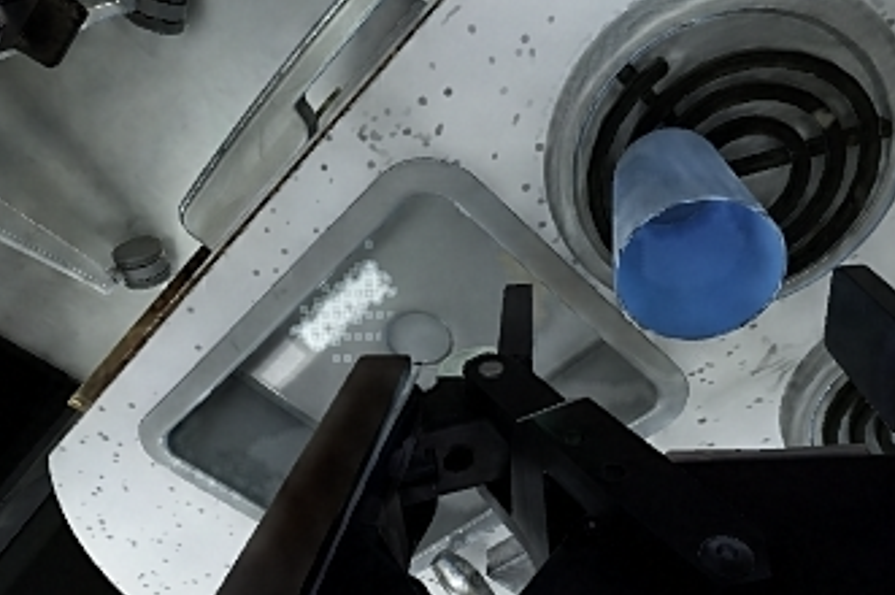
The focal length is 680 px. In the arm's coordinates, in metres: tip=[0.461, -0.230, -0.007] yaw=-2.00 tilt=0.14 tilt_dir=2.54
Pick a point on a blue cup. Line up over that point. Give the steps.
Blue cup: pixel (701, 263)
Going straight down, the gripper lands at: (635, 154)
Gap right in the picture ≈ 0.020 m
Gap up in the picture ≈ -0.029 m
Picture right, in the arm's axes = (cos(yaw), sin(yaw)) = (cos(-2.00), sin(-2.00)) = (-0.416, -0.909)
Picture up, in the arm's axes = (-sin(yaw), cos(yaw)) = (0.909, -0.416)
Move = gap right * picture right + gap up * picture up = 0.020 * (-0.416, -0.909) + (-0.029) * (0.909, -0.416) = (-0.035, -0.006) m
Goal = tip + move = (0.461, -0.230) + (-0.035, -0.006) = (0.426, -0.236) m
Length of the move = sqrt((-0.035)^2 + (-0.006)^2) = 0.036 m
Already lined up (within 0.02 m)? 0.036 >= 0.02, so no
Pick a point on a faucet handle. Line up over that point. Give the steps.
Faucet handle: pixel (461, 577)
Going straight down, the gripper lands at: (635, 154)
Gap right in the picture ≈ -0.091 m
Gap up in the picture ≈ -0.236 m
Picture right, in the arm's axes = (cos(yaw), sin(yaw)) = (cos(-2.00), sin(-2.00)) = (-0.416, -0.909)
Picture up, in the arm's axes = (-sin(yaw), cos(yaw)) = (0.909, -0.416)
Move = gap right * picture right + gap up * picture up = -0.091 * (-0.416, -0.909) + (-0.236) * (0.909, -0.416) = (-0.177, 0.181) m
Goal = tip + move = (0.461, -0.230) + (-0.177, 0.181) = (0.284, -0.049) m
Length of the move = sqrt((-0.177)^2 + 0.181^2) = 0.253 m
Already lined up (within 0.02 m)? 0.253 >= 0.02, so no
